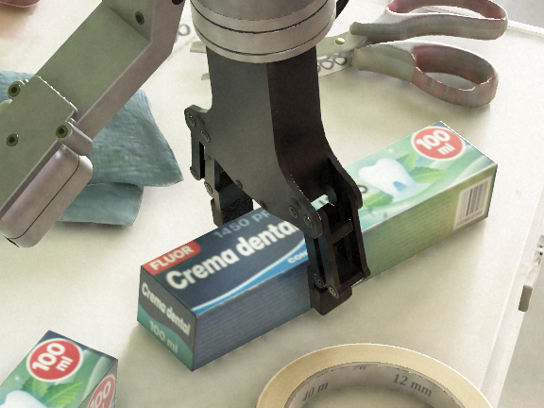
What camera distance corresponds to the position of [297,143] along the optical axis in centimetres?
82.7

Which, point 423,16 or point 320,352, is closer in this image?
point 320,352

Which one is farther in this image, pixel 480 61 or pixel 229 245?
pixel 480 61

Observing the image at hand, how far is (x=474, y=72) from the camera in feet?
3.426

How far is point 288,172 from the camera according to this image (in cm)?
82.8

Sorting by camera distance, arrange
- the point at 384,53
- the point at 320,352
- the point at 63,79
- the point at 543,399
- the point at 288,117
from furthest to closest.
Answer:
the point at 543,399 > the point at 384,53 > the point at 320,352 > the point at 288,117 > the point at 63,79

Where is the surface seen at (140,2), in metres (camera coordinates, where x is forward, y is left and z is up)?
(0.741, 0.048, 0.074)

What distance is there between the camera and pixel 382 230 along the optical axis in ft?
2.998

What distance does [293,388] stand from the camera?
85.4cm

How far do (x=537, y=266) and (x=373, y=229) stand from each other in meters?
0.114

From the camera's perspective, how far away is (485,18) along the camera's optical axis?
1.064m

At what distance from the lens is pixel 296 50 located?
78.0 cm

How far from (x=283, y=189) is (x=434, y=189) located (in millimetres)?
119

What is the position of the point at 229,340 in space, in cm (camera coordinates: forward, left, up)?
(87.9, 1.9, -5.9)

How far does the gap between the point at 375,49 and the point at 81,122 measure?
321 mm

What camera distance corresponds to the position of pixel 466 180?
938 millimetres

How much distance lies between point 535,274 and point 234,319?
7.04 inches
